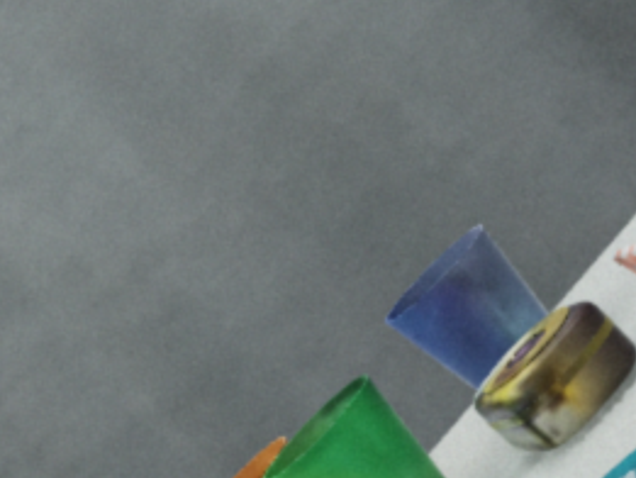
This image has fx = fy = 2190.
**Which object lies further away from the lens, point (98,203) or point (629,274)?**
Point (98,203)

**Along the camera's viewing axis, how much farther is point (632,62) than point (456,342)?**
0.6 m

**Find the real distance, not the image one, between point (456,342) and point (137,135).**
0.5 m

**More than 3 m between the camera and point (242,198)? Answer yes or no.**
No

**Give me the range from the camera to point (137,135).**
1.6 m

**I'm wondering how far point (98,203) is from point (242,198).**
0.1 m

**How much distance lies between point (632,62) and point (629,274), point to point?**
0.5 m

